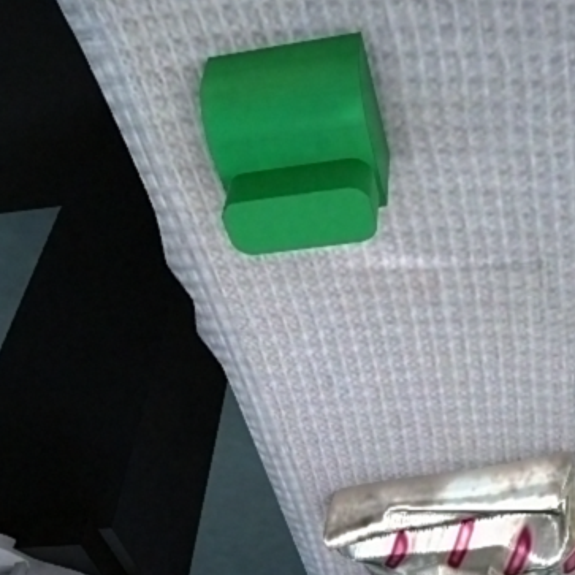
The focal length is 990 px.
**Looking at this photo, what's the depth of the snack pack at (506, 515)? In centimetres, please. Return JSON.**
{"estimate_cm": 55.4}

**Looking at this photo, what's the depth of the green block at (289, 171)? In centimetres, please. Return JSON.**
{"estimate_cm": 38.0}

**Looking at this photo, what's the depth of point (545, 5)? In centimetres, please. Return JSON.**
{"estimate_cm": 36.1}

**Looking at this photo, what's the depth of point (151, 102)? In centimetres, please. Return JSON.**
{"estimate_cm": 41.1}

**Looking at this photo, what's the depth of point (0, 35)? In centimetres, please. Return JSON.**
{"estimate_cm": 106.5}

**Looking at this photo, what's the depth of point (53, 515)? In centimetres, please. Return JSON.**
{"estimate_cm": 67.2}

